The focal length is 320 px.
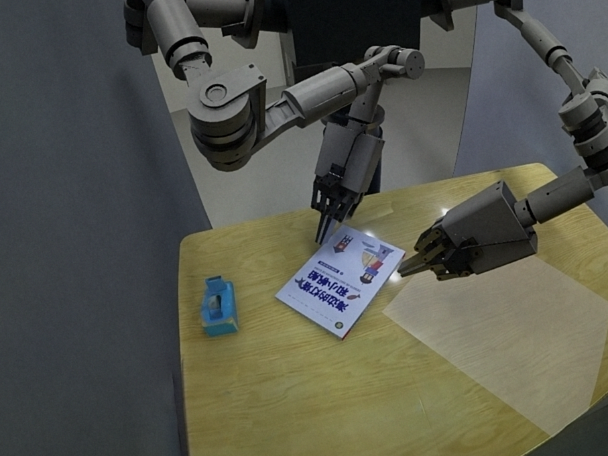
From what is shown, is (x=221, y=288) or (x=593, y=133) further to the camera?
(x=221, y=288)

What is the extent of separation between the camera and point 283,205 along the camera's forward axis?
1.885 meters

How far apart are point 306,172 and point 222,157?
1.787 m

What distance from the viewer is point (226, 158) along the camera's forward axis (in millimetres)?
337

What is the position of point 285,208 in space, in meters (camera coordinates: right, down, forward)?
(-0.108, -0.110, 1.862)

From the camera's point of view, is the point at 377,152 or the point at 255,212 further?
the point at 255,212

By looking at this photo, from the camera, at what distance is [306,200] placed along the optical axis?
6.222ft

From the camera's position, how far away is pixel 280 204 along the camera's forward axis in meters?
1.892

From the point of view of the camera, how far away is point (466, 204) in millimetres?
370

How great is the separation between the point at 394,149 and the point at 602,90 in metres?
1.984

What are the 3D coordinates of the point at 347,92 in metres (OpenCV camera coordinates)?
(0.057, -0.179, 0.399)

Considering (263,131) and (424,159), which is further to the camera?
(424,159)

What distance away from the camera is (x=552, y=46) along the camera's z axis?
43.3cm

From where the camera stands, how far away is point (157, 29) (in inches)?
13.43

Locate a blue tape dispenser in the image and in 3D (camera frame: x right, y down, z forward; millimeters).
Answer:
(222, 290), at (-147, 111, 563)

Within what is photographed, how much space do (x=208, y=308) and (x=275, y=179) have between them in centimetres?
162.7

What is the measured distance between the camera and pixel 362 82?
0.406 meters

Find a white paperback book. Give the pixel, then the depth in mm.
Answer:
[349,294], 540 mm

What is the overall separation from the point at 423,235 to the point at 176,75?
1.311 ft
